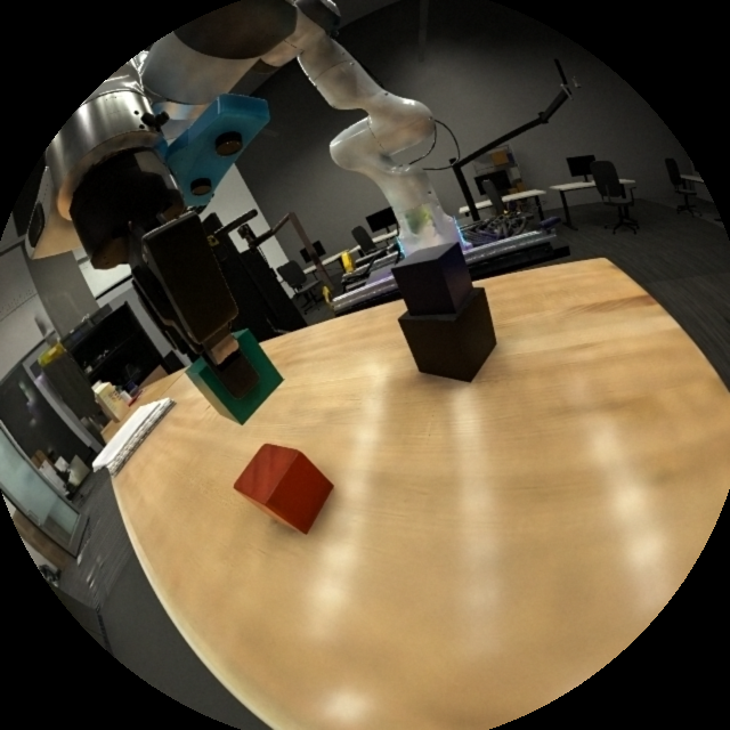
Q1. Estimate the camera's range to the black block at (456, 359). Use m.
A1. It's roughly 0.231 m from the lens.

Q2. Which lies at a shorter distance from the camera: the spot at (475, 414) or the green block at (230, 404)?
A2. Should be the green block at (230, 404).

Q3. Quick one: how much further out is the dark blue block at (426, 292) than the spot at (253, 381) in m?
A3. The gap is 0.062 m.

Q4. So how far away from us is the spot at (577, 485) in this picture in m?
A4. The depth is 0.115 m.

